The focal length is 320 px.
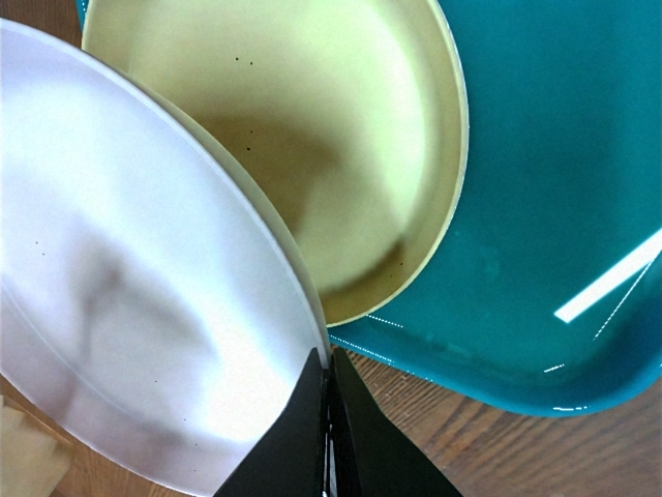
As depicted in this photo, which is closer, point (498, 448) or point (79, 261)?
point (79, 261)

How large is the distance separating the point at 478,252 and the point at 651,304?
7.0 cm

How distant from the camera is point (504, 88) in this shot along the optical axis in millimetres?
123

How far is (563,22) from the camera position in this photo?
0.360 ft

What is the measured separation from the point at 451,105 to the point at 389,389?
17.9 cm

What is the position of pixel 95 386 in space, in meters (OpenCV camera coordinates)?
(-0.127, 0.074, 0.170)

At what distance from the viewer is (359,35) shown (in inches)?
4.89

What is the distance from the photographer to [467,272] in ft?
0.52

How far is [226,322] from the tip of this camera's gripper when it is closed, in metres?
0.04

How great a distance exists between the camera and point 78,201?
0.368ft

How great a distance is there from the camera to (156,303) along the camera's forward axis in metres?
0.12

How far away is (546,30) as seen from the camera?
0.367ft

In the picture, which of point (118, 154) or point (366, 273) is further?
point (366, 273)

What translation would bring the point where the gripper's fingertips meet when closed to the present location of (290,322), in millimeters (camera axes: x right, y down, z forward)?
(-13, -11, 8)

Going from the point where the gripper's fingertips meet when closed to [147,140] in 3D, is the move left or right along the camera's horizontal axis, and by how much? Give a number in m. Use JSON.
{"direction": "left", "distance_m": 0.053}

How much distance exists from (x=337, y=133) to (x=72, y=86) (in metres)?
0.09

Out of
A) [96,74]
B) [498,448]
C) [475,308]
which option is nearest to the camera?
[96,74]

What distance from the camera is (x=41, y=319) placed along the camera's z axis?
15.9 centimetres

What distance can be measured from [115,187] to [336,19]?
104 mm

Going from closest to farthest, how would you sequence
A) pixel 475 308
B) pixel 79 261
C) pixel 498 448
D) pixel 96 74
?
pixel 96 74 → pixel 79 261 → pixel 475 308 → pixel 498 448

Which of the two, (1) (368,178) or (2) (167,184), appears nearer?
(2) (167,184)

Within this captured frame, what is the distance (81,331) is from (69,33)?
0.17 m

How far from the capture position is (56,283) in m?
0.14

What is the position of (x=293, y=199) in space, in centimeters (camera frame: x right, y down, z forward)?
(-2.0, -2.5, 16.3)

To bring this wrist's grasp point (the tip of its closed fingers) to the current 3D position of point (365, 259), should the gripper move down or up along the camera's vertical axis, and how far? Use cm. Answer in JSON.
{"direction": "up", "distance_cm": 3.0}

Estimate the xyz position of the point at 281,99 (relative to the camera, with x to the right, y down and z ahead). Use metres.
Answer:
(-0.022, -0.068, 0.144)

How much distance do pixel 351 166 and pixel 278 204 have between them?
0.04m
